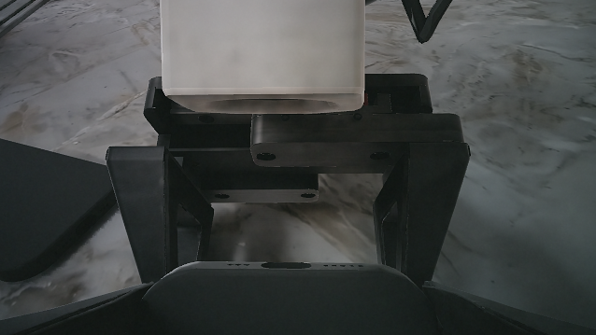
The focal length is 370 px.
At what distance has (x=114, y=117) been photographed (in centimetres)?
28.0

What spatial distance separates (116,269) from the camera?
174 millimetres

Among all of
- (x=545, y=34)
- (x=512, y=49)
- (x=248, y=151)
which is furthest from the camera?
(x=545, y=34)

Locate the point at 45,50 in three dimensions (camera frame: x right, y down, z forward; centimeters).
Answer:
(-26.5, -12.2, 39.1)

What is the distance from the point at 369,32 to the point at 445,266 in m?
0.29

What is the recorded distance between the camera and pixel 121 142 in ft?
0.83

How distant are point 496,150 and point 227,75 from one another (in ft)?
0.72

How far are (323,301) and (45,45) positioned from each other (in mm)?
451

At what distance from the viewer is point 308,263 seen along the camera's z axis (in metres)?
0.10

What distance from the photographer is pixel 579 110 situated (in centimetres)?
26.0

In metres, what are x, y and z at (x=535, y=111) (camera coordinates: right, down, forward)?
(0.167, -0.039, 0.261)

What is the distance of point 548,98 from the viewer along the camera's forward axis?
0.27 m

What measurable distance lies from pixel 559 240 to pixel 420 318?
127mm

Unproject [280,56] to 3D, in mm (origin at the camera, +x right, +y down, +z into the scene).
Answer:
(-2, -16, 53)

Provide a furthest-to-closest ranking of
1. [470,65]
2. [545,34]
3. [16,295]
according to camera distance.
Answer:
[545,34], [470,65], [16,295]

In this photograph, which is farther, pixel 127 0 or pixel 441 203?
pixel 127 0

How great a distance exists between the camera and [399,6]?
0.45m

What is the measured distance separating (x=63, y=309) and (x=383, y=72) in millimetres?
294

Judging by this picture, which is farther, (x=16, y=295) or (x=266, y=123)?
(x=16, y=295)

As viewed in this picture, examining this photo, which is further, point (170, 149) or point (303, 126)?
point (170, 149)

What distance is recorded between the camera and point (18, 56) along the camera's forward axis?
0.38m

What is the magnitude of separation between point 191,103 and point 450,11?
450mm

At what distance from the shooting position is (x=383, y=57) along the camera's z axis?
0.34 metres
